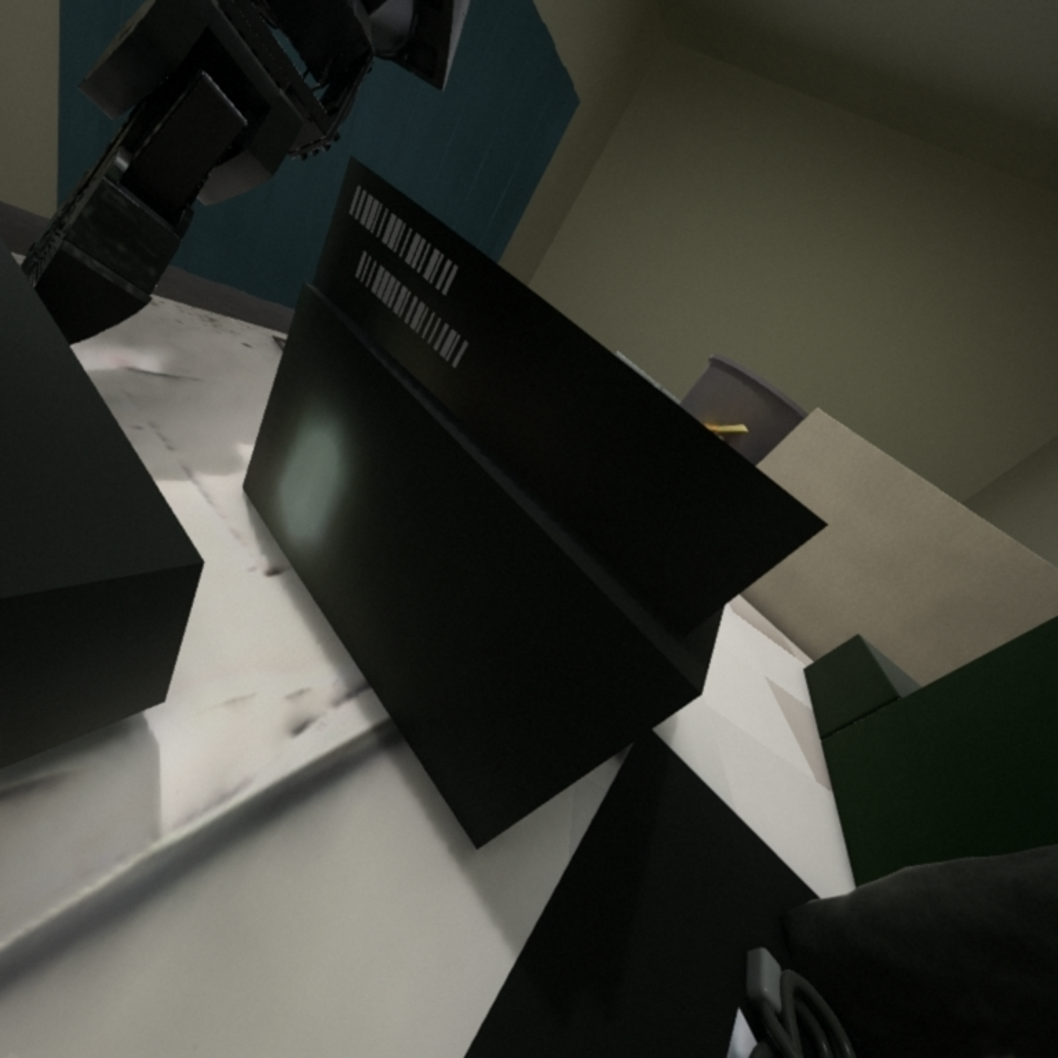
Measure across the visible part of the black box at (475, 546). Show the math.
Physical size ≈ 23.9 cm
Endpoints: (300, 292), (618, 752)
Apparent size = √((618 − 300)² + (752 − 292)²) = 559 px
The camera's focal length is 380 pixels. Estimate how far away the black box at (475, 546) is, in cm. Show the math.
Depth = focal length × physical size / apparent size = 380 × 23.9 / 559 = 16.2 cm
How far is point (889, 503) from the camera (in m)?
0.633
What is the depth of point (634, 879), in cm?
19.6
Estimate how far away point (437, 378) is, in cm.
16.1
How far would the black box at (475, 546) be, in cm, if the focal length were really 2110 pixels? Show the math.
Depth = focal length × physical size / apparent size = 2110 × 23.9 / 559 = 90.2 cm
